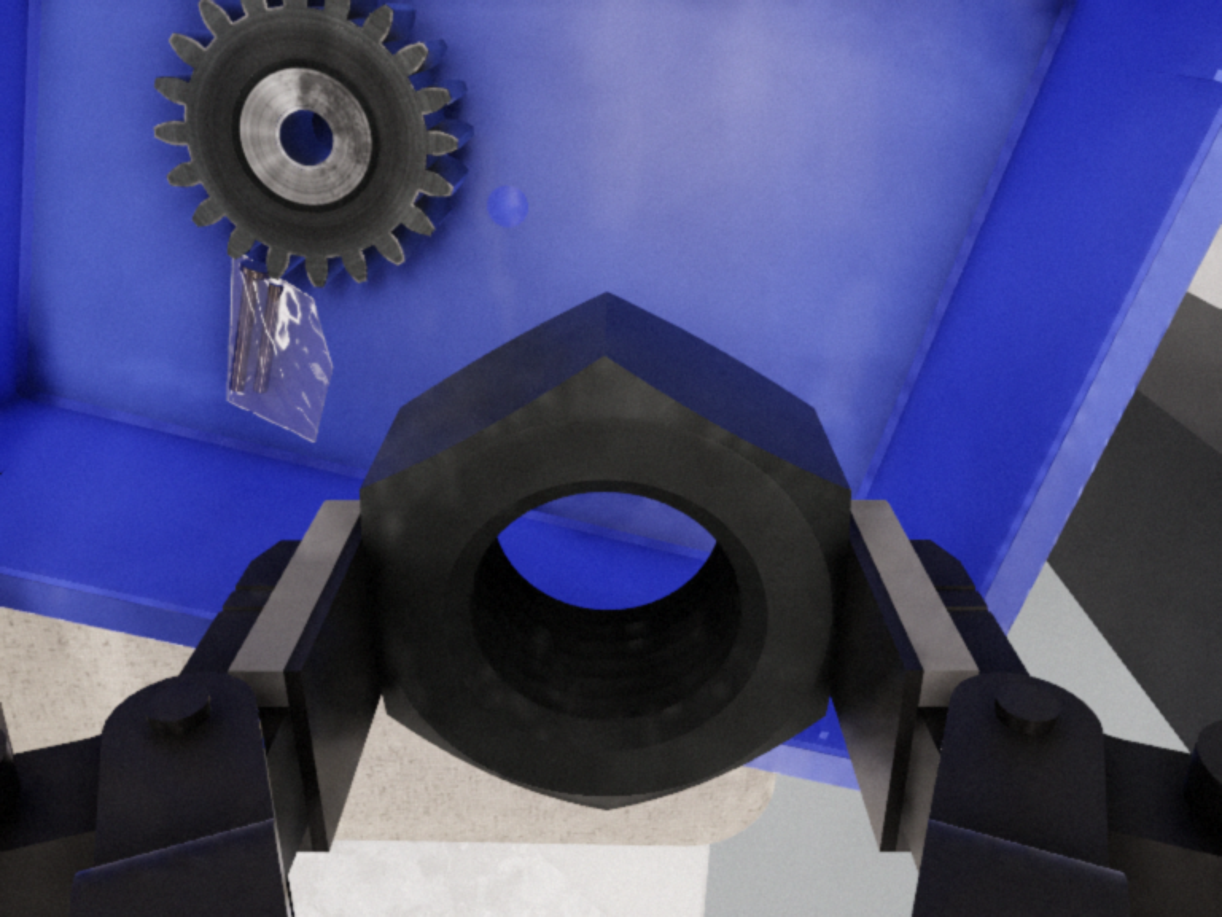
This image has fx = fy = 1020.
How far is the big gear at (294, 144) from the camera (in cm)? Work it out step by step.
Actual span ≈ 4.9 cm
Opposite edges: (170, 144), (464, 144)
Span in pixels = 464 - 170 = 294 px
Depth = focal length × actual span / span in pixels = 1020 × 4.9 / 294 = 17.0 cm
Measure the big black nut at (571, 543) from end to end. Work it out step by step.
Actual span ≈ 5.9 cm
Opposite edges: (380, 448), (833, 675)
Span in pixels = √((833 - 380)² + (675 - 448)²) = 507 px
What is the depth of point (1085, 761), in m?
0.08
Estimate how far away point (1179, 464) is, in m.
0.52
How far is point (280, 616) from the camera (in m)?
0.10
